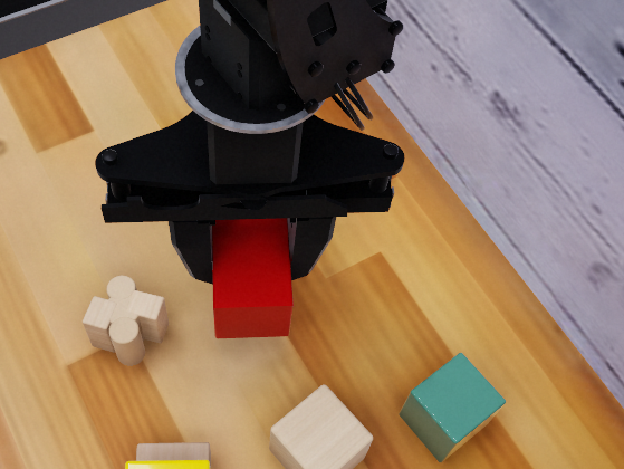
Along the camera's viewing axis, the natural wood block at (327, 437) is 31.7 cm out.
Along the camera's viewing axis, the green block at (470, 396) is 32.9 cm out.
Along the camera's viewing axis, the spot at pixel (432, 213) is 40.7 cm out.
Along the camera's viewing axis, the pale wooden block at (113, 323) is 33.6 cm out.
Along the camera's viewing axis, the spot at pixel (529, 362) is 37.1 cm out.
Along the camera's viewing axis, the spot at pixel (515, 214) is 37.5 cm out.
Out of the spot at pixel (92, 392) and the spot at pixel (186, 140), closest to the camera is the spot at pixel (186, 140).
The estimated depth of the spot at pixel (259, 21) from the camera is 20.2 cm.
